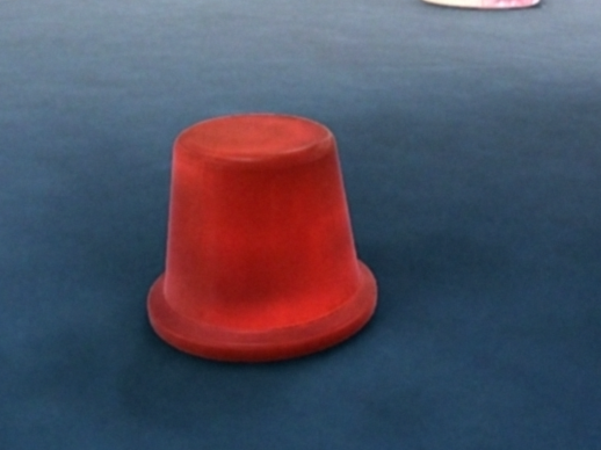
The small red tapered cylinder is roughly 2.5 centimetres across.
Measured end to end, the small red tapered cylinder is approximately 3.6 centimetres.
